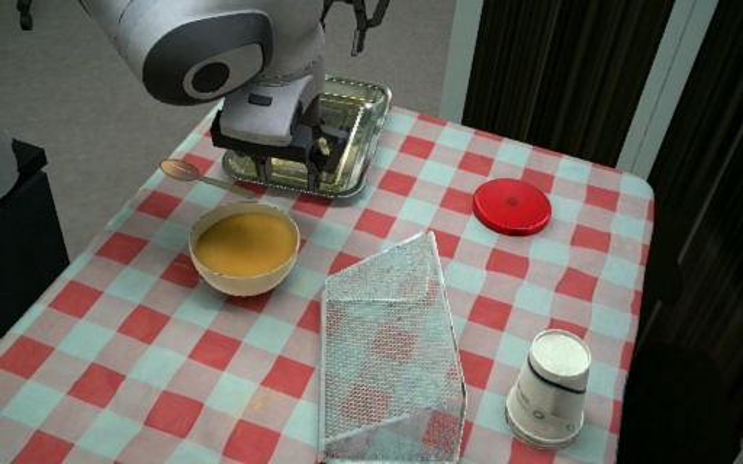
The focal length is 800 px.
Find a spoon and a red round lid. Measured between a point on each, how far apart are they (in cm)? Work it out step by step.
Spoon: at (179, 171), depth ≈ 99.9 cm
Red round lid: at (502, 215), depth ≈ 96.7 cm
Gap across the image ≈ 40.2 cm
Depth gap = 99.9 - 96.7 = 3.2 cm
Distance = sqrt(gap across the image^2 + depth gap^2) = sqrt(40.2^2 + 3.2^2) = 40.3 cm
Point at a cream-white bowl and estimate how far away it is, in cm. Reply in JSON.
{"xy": [208, 218], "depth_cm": 86.9}
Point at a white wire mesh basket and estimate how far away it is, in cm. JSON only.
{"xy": [340, 437], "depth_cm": 68.9}
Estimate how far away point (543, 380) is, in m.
0.697
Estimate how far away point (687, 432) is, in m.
1.134
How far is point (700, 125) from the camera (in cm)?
115.2
